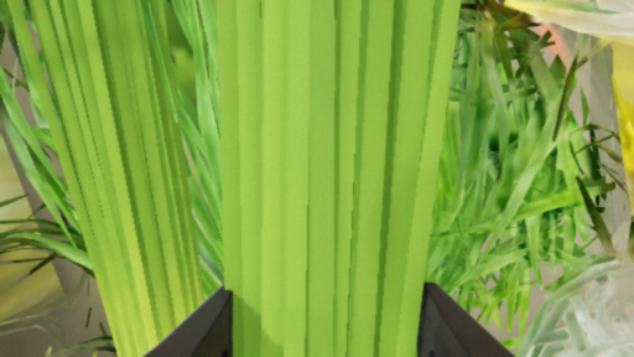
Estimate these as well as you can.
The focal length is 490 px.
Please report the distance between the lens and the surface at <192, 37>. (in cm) 20.3 cm
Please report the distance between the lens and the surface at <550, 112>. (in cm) 23.0 cm
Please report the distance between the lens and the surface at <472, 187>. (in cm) 22.8 cm
